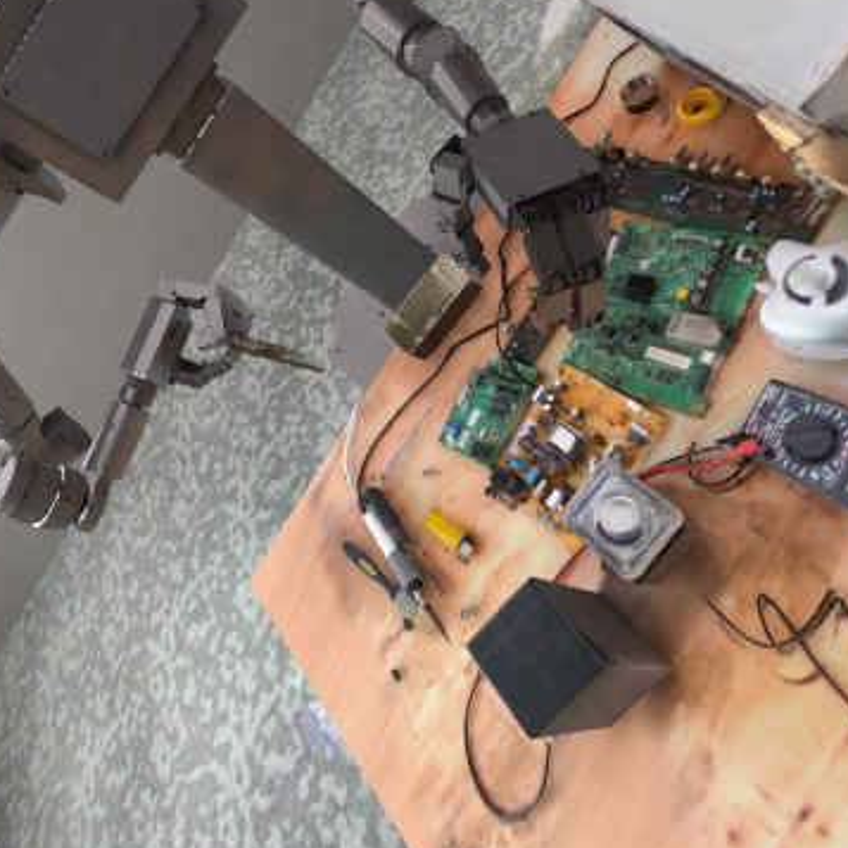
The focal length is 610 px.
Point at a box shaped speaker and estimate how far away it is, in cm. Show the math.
Location: (618, 521)
Edges: (603, 559), (654, 492)
Size in pixels = sqrt((654 - 603)**2 + (559 - 492)**2) = 84 px
Physical size ~ 7.3 cm
Depth = focal length * physical size / size in pixels = 610 * 7.3 / 84 = 53.0 cm
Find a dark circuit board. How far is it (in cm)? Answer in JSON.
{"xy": [649, 188], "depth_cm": 70.9}
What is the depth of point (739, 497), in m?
0.543
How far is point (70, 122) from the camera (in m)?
0.744
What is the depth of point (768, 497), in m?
0.529
